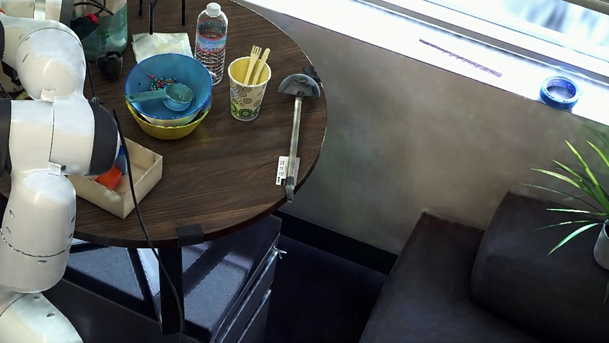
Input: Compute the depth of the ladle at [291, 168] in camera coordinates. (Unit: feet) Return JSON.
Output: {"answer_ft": 8.2}
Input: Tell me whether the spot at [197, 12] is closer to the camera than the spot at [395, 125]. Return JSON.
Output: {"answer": true}
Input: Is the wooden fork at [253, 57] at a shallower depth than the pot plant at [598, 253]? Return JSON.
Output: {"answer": true}
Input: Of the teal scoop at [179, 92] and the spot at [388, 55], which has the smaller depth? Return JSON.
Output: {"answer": "teal scoop at [179, 92]"}
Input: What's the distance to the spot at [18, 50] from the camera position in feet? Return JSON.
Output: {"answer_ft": 6.5}
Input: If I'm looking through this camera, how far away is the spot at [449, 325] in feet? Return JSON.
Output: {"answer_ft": 10.2}
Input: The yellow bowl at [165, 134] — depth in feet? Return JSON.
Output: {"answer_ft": 8.2}
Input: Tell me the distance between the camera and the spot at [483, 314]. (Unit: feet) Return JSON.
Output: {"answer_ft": 10.3}
